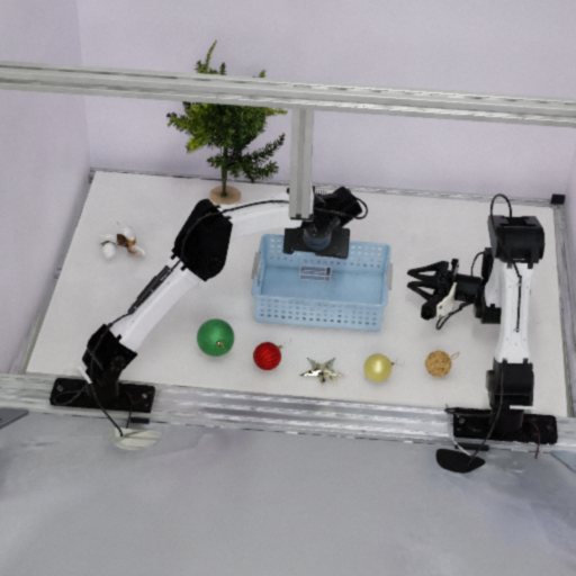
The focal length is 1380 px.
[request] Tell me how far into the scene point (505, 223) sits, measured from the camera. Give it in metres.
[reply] Point (505, 223) sits 2.6 m from the camera.
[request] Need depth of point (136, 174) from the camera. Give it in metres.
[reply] Measured from the camera, point (136, 174) is 3.3 m away.
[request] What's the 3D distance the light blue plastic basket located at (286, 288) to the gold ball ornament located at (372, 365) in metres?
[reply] The real-world distance between the light blue plastic basket located at (286, 288) and the gold ball ornament located at (372, 365) is approximately 0.3 m.
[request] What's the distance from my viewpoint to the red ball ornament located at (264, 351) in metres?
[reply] The distance from the camera to the red ball ornament located at (264, 351) is 2.8 m.
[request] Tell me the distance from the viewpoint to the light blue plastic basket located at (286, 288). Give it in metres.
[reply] Seen from the camera, the light blue plastic basket located at (286, 288) lies at a depth of 3.0 m.
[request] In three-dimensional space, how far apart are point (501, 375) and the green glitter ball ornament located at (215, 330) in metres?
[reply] Point (501, 375) and the green glitter ball ornament located at (215, 330) sit about 0.6 m from each other.
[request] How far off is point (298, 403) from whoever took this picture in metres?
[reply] The camera sees point (298, 403) at a depth of 2.8 m.
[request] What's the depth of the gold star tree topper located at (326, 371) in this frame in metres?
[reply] The z-distance from the camera to the gold star tree topper located at (326, 371) is 2.8 m.
